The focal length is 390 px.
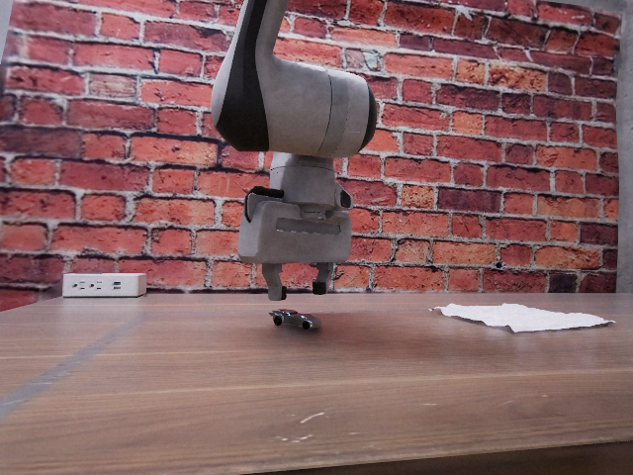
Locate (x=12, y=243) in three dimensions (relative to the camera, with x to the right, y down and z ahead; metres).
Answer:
(-0.644, 0.014, 0.830)

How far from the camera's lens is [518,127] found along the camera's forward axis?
1.076 metres

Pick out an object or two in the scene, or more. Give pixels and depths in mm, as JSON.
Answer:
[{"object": "white tissue", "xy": [517, 322], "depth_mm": 567}, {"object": "white box", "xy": [132, 284], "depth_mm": 791}]

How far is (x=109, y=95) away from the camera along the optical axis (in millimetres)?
886

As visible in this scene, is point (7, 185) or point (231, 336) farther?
point (7, 185)

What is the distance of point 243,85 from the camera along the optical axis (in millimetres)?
367

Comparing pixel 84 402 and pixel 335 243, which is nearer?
pixel 84 402

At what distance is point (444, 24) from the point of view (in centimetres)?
106.6

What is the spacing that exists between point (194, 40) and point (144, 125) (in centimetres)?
24.0

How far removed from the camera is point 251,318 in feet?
1.929

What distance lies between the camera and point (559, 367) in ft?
1.179

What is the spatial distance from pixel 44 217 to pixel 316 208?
26.62 inches

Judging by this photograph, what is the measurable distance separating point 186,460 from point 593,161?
50.84 inches

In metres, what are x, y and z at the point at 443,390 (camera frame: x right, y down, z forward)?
(0.095, 0.114, 0.294)

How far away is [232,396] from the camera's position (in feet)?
0.898

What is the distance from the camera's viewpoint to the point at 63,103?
86.7 centimetres

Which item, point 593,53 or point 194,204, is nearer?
point 194,204

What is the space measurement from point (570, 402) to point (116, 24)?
108.2 centimetres
